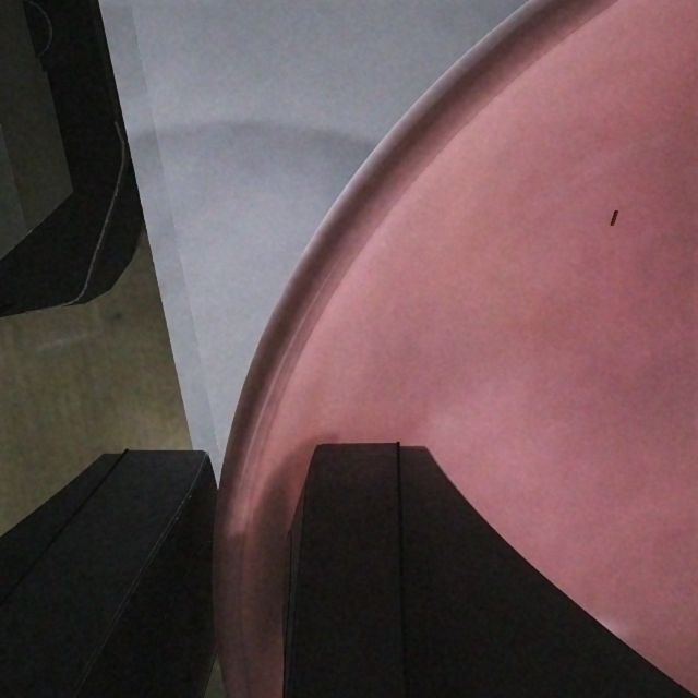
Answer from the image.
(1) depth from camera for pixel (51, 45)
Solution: 26.2 inches.
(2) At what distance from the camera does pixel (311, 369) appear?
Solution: 3.5 inches.
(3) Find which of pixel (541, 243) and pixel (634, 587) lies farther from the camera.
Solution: Pixel (634, 587).
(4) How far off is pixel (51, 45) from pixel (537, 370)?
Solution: 25.9 inches.
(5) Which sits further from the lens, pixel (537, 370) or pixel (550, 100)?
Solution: Pixel (537, 370).
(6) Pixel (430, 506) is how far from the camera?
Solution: 2.8 inches.
